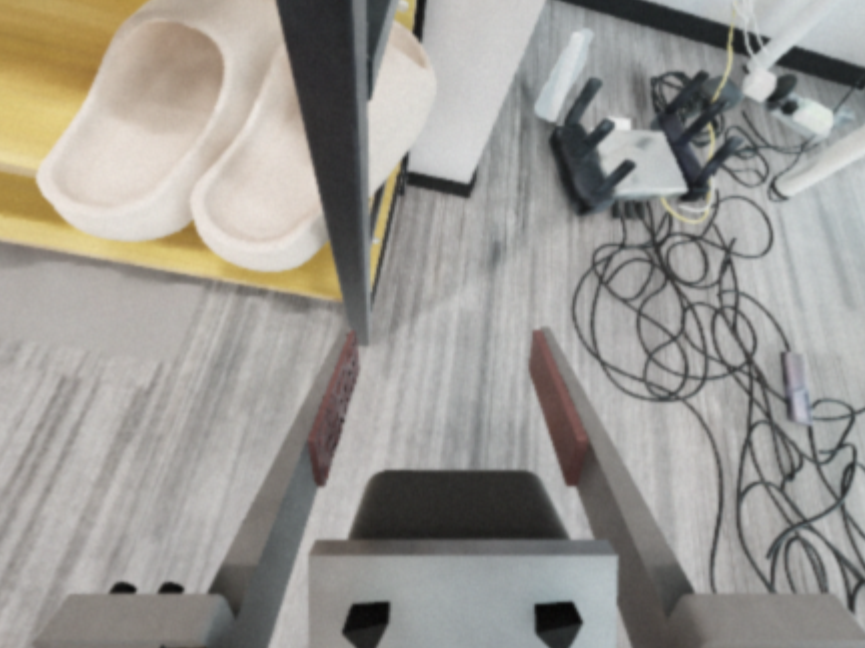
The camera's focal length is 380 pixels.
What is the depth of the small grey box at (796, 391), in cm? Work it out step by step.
Actual size: about 13.0 cm
Edges: (791, 352), (801, 425)
Size in the image = sqrt((801 - 791)^2 + (425 - 352)^2) = 74 px
Distance from the camera = focal length * actual size / size in the image = 380 * 13.0 / 74 = 66.8 cm
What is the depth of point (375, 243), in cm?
53.8
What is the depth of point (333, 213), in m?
0.24
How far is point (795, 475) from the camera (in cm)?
64.8
